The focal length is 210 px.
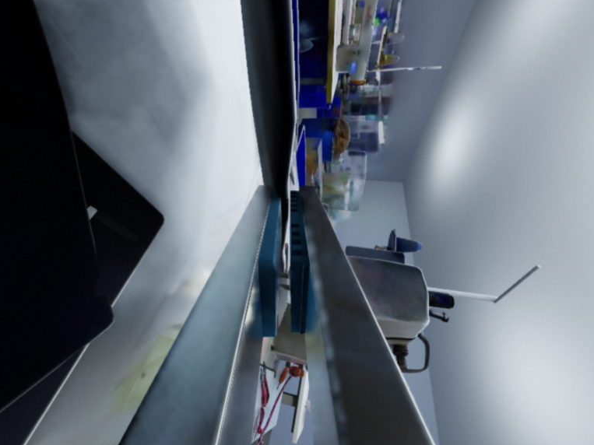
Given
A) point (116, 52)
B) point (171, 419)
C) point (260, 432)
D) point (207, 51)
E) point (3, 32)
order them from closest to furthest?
point (171, 419) → point (3, 32) → point (116, 52) → point (207, 51) → point (260, 432)

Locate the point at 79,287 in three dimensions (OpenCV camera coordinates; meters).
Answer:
(-0.097, 0.029, 0.095)

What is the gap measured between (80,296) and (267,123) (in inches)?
4.47

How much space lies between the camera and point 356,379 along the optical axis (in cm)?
2.1

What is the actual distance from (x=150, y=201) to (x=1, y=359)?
0.281 feet

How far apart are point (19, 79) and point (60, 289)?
0.076 meters

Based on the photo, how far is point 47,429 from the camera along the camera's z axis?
0.095 m

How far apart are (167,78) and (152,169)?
6.0 cm

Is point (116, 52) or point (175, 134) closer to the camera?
point (116, 52)

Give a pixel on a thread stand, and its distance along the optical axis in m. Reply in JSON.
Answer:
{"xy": [486, 298], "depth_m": 0.757}

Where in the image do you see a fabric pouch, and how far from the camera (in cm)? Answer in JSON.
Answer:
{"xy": [279, 95], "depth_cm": 4.9}

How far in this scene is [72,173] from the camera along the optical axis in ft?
0.277

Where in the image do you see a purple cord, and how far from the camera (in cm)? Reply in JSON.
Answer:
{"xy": [259, 430], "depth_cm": 41.4}

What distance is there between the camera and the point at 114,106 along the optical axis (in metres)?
0.107

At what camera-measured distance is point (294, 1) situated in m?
0.562

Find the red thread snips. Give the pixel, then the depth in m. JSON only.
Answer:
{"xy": [265, 402], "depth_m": 0.447}

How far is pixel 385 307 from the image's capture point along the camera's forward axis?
218mm

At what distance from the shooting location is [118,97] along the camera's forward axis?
10.8 cm

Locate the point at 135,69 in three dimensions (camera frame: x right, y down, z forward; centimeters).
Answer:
(-8.7, -8.3, 11.5)

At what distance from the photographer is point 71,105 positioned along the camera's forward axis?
0.090m

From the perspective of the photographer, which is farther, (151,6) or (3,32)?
(151,6)
